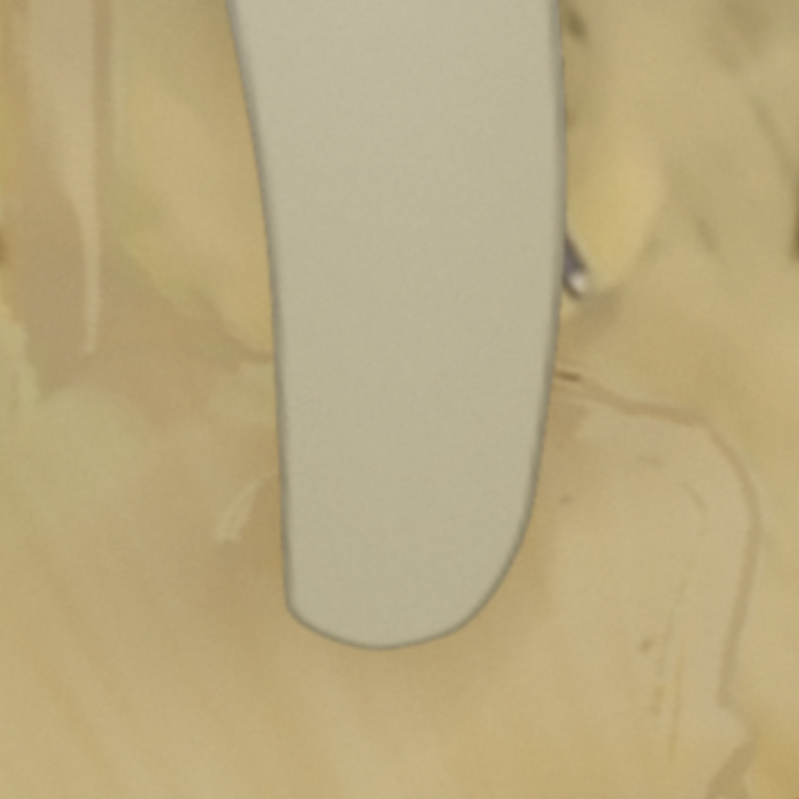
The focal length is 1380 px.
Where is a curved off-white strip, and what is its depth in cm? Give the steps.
Position in the image: (434, 344)
Endpoints: (255, 159), (565, 117)
Apparent size = √((565 - 255)² + (159 - 117)²) = 313 px
True size ≈ 2.2 cm
Distance from the camera = focal length × true size / apparent size = 1380 × 2.2 / 313 = 9.7 cm
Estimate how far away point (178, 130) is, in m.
0.098
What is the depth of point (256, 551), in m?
0.122
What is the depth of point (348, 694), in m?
0.133
